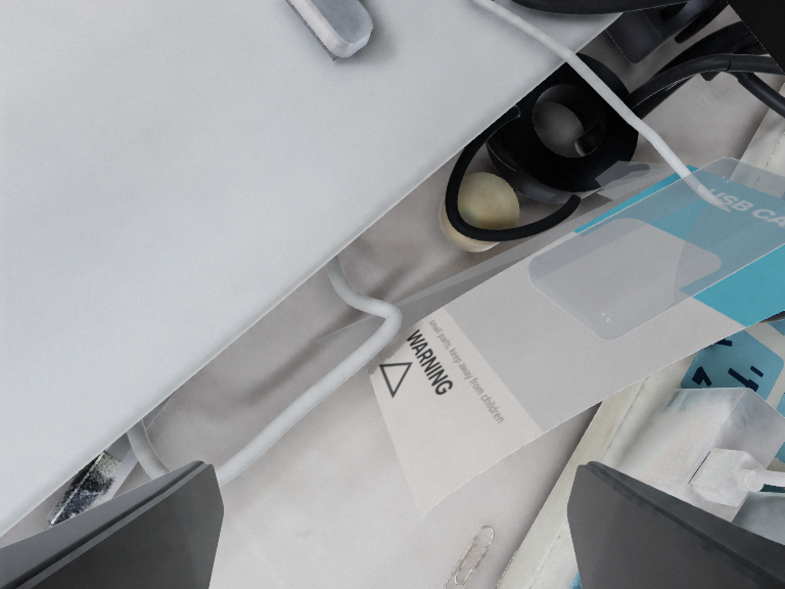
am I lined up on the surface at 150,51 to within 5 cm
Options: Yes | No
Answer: No
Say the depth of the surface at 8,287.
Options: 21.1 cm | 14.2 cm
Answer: 21.1 cm
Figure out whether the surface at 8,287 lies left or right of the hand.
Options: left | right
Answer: left
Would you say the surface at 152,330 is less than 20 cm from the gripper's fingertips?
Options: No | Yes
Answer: Yes
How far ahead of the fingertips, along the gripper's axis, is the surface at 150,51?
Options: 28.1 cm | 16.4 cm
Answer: 16.4 cm
